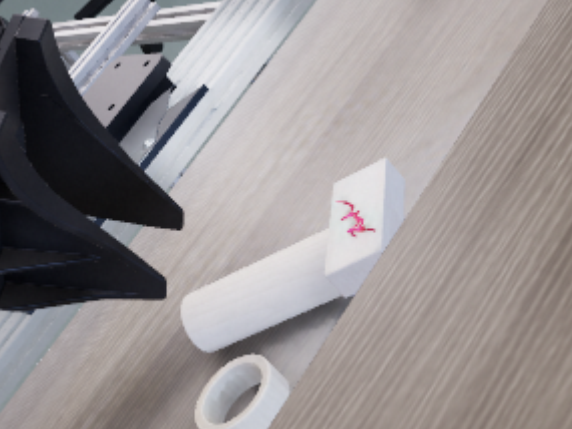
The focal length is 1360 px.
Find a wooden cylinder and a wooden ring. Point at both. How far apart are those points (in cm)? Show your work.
Wooden cylinder: at (290, 293), depth ≈ 61.7 cm
Wooden ring: at (209, 399), depth ≈ 61.4 cm
Gap across the image ≈ 6.0 cm
Depth gap = 61.7 − 61.4 = 0.3 cm
Straight-line distance = √(gap across the image² + depth gap²) = √(6.0² + 0.3²) = 6.0 cm
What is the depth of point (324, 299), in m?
0.62
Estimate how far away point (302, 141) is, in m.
0.76
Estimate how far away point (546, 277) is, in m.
0.34
